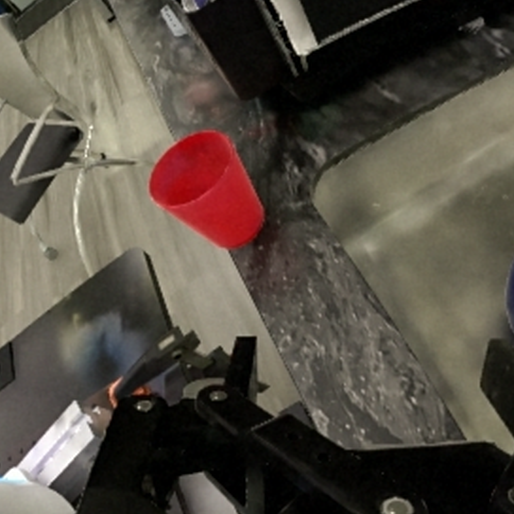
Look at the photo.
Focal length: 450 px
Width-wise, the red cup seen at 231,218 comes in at 6.5 cm.
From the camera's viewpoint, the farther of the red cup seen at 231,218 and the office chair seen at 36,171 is the office chair.
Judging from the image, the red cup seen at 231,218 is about 10.5 cm long.
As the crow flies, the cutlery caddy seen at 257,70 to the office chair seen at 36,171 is 124.1 cm.
